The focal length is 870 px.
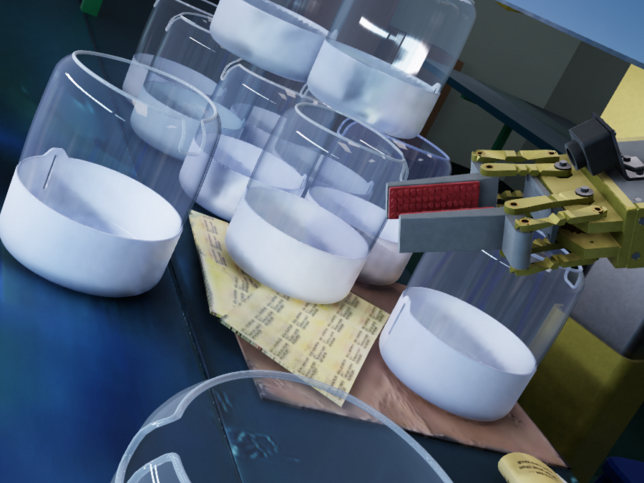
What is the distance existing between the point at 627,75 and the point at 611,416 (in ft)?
1.560

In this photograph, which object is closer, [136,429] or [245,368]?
[136,429]

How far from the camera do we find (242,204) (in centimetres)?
104.6

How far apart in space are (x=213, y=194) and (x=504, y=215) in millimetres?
733

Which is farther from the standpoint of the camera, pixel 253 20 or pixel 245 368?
pixel 253 20

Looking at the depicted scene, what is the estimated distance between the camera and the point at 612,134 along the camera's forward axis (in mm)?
495

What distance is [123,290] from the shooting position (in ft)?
2.781

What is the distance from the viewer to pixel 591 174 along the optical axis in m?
0.512

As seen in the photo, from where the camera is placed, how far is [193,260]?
1.033 m

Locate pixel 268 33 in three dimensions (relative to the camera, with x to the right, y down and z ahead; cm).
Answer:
(-7.2, -28.0, 117.5)

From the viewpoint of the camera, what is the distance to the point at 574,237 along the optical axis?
507 millimetres

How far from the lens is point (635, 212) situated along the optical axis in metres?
0.486

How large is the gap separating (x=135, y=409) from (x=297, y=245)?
343 millimetres

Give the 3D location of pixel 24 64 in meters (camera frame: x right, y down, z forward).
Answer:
(-0.495, -0.294, 1.443)

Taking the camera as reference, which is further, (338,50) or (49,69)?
(49,69)

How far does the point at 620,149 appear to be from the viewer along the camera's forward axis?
54.9cm
